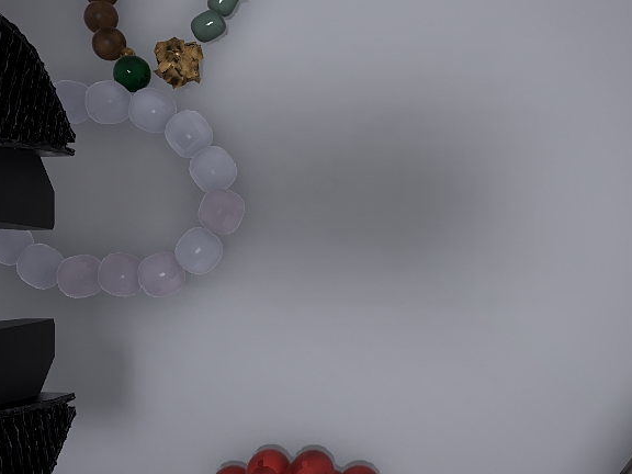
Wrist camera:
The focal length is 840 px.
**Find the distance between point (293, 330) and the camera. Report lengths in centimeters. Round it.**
24cm

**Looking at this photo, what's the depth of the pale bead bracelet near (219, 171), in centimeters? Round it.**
23cm

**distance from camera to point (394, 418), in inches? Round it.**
9in

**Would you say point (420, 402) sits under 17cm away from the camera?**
No

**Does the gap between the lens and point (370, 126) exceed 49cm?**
No

